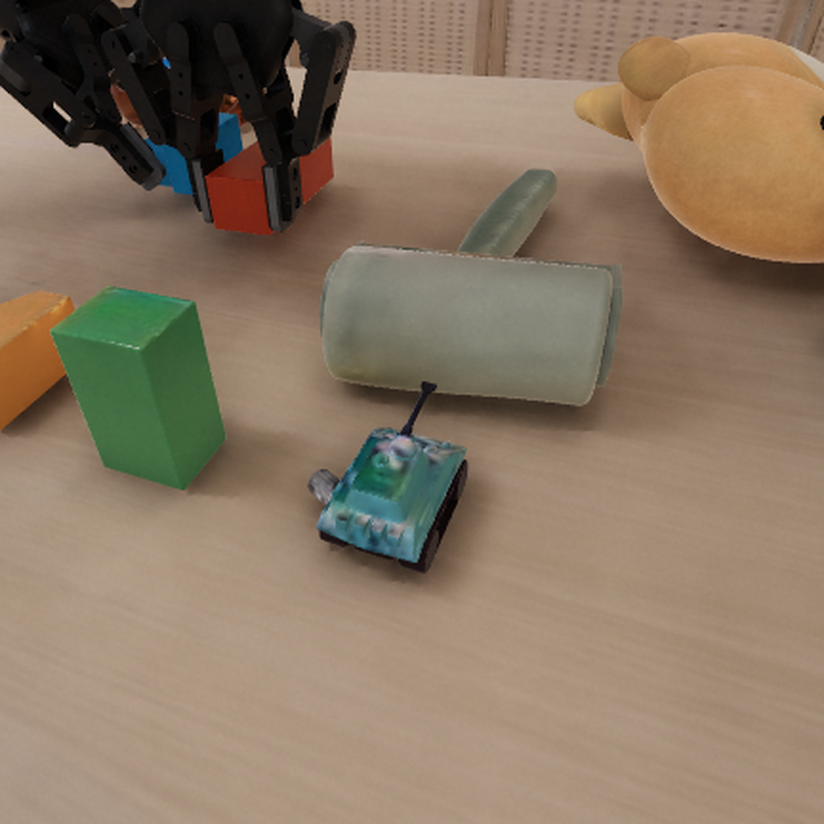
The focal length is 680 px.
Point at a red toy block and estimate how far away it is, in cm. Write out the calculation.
Position in the image: (235, 178)
Edge pixels: (234, 156), (243, 232)
Span in the image = √((243 − 234)² + (232 − 156)²) = 77 px
Actual span ≈ 4.6 cm
Depth = focal length × actual span ÷ span in the image = 680 × 4.6 ÷ 77 = 40.6 cm
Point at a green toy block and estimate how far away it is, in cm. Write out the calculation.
Position in the image: (151, 395)
Edge pixels: (110, 286), (189, 484)
Span in the image = √((189 − 110)² + (484 − 286)²) = 213 px
Actual span ≈ 7.6 cm
Depth = focal length × actual span ÷ span in the image = 680 × 7.6 ÷ 213 = 24.3 cm
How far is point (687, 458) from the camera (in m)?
0.245
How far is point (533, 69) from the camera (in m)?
1.278
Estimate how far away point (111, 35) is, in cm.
35.0
